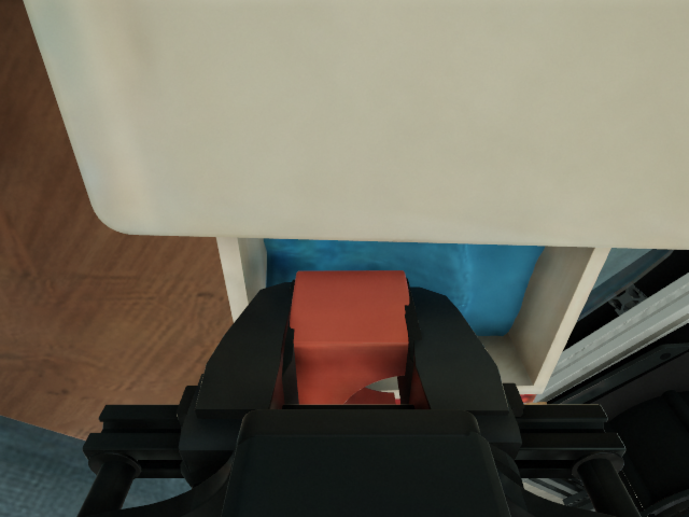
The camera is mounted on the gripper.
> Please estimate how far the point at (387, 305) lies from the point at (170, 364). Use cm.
21.4 cm
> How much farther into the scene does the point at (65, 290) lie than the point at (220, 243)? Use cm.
11.5 cm
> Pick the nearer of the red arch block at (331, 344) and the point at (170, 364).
the red arch block at (331, 344)
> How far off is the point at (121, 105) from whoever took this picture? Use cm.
7.6 cm
